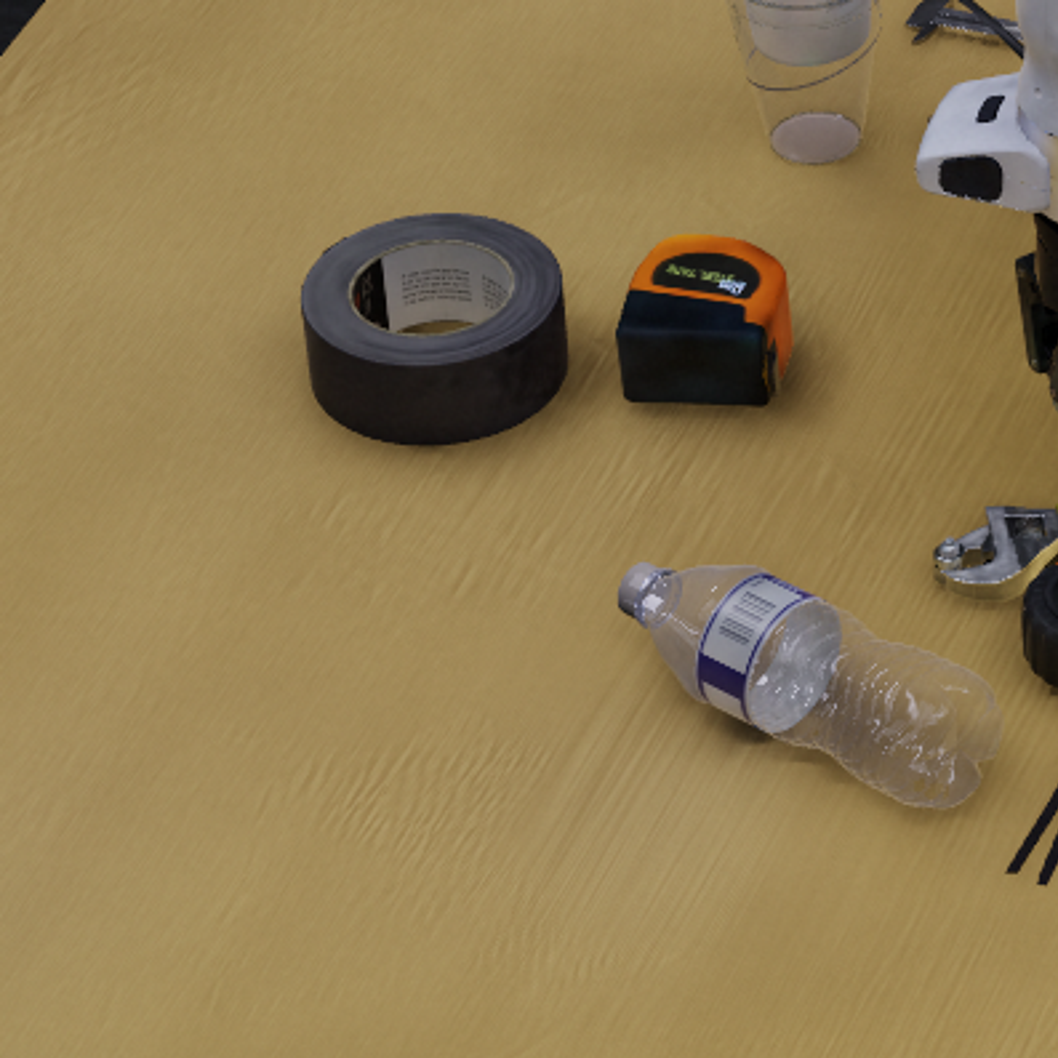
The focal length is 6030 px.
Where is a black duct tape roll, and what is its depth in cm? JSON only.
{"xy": [481, 366], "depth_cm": 289.3}
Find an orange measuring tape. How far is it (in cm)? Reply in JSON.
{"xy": [720, 305], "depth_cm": 291.4}
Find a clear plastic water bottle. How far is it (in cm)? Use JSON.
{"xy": [816, 691], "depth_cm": 268.4}
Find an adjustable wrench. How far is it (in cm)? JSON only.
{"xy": [1024, 526], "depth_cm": 282.7}
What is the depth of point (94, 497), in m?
2.897
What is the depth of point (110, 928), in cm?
265.5
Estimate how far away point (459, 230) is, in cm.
297.1
